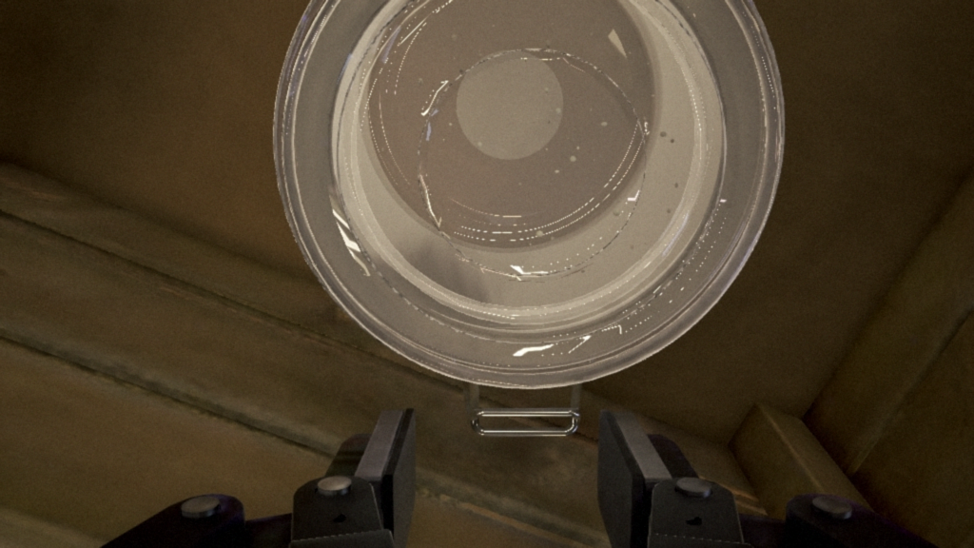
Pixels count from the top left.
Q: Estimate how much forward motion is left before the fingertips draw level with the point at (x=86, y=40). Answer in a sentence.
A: Along the tool axis, the point at (x=86, y=40) sits beyond the tool tip by 7.7 centimeters.
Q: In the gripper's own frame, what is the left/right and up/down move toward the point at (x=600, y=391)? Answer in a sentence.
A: To line the gripper up with the point at (x=600, y=391) in its own frame, it should move 3.8 centimeters to the right and 1.8 centimeters down.
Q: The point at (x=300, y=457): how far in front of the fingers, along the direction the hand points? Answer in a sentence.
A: Ignoring sideways offset, the point at (x=300, y=457) is ahead of the fingertips along the tool axis by 0.6 centimeters.
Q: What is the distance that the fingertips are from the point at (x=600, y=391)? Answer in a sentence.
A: The gap between the jaw tips and the point at (x=600, y=391) is about 11.1 centimeters.
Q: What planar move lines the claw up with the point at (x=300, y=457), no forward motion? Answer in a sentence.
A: To face the point at (x=300, y=457) head-on, the hand should translate 4.7 centimeters to the left and 0.3 centimeters down.
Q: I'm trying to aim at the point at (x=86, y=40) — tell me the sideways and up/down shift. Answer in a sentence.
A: To center the point at (x=86, y=40) on the tool axis, the gripper moves 12.8 centimeters to the left and 10.1 centimeters up.
